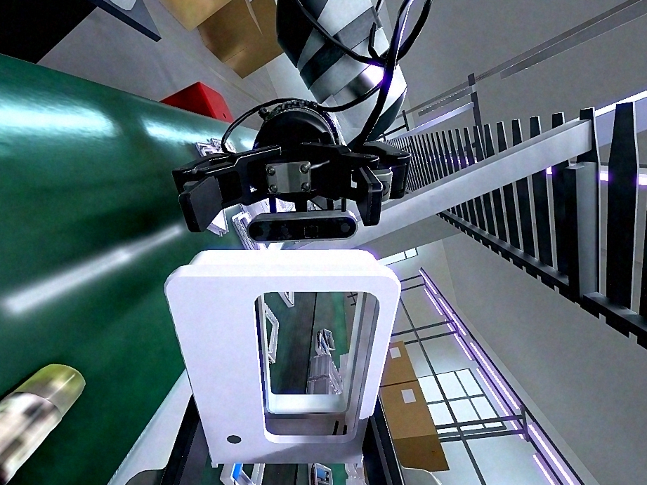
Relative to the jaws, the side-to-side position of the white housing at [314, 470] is 4.0cm right.
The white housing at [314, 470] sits 43.5cm from the camera.
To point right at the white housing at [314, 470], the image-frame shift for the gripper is down.
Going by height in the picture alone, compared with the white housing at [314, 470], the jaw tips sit higher.
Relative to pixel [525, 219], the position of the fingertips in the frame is lower.
